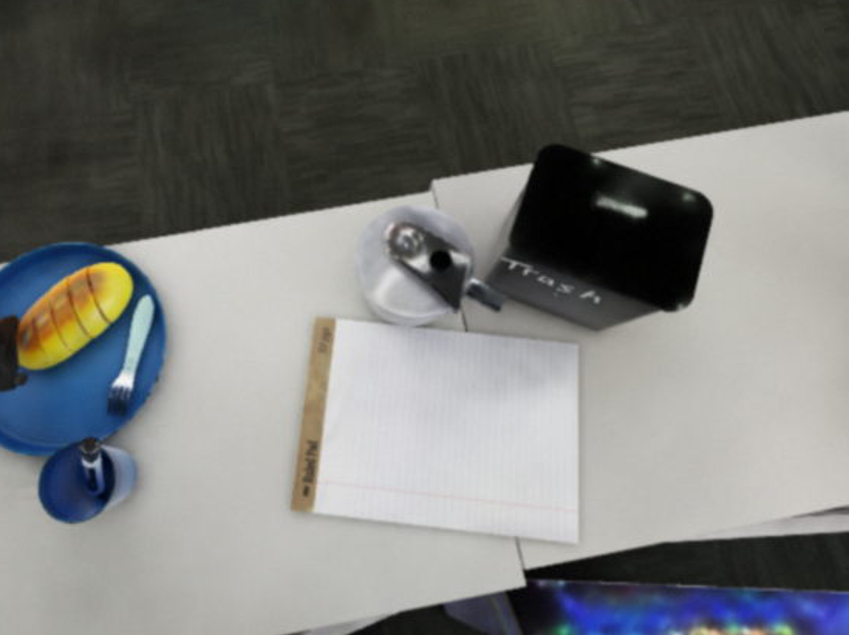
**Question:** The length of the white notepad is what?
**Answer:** 12.3 inches

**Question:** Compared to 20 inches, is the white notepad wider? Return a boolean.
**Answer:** False

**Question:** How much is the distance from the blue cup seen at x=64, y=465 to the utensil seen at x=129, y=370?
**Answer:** 4.6 inches

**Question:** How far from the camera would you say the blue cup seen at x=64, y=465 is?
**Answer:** 22.6 inches

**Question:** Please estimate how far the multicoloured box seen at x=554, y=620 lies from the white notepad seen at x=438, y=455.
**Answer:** 8.6 inches

